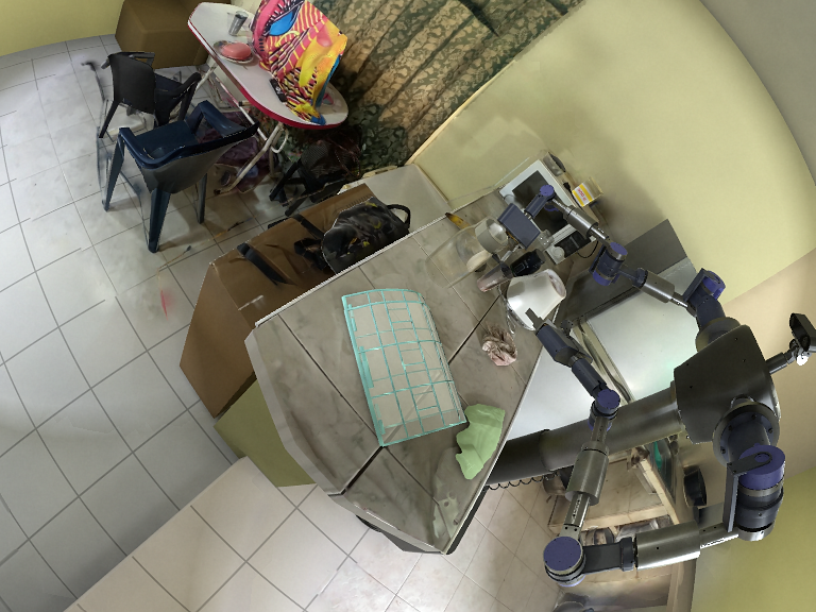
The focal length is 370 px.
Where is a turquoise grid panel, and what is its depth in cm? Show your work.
Pixel: (406, 329)
Endpoints: (385, 301), (423, 435)
Size in the image = sqrt((423 - 385)^2 + (435 - 301)^2) = 139 px
Actual size ≈ 30.1 cm
Depth = focal length * actual size / size in the image = 370 * 30.1 / 139 = 80.1 cm
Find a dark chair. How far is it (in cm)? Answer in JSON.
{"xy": [154, 95], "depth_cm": 146.6}
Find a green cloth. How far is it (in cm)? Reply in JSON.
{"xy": [491, 424], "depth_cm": 89.0}
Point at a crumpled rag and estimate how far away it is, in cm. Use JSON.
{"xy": [507, 352], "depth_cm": 105.4}
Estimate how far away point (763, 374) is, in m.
0.56
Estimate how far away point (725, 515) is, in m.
0.42
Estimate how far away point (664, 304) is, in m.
1.20
